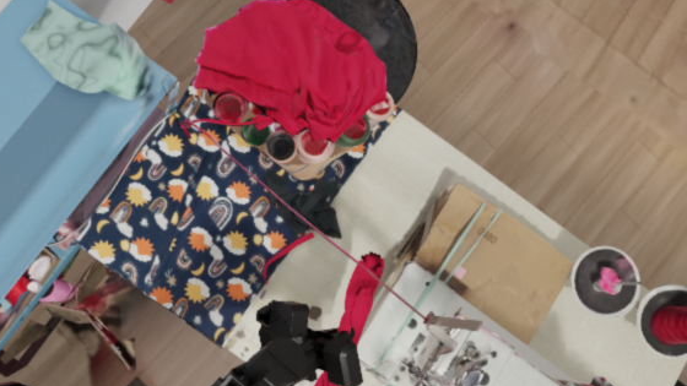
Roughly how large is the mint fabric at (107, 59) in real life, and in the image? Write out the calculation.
Actual size ~ 21.5 cm
Opposite edges: (26, 31), (153, 75)
Size in pixels = sqrt((153 - 26)**2 + (75 - 31)**2) = 134 px
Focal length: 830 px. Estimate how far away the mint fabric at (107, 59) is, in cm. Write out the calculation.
Depth = focal length * actual size / size in pixels = 830 * 21.5 / 134 = 133.2 cm
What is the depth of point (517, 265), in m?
1.45
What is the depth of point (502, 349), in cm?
118.7
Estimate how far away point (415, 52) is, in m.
1.78
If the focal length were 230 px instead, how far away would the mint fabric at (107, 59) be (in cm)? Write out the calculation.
Depth = focal length * actual size / size in pixels = 230 * 21.5 / 134 = 36.9 cm
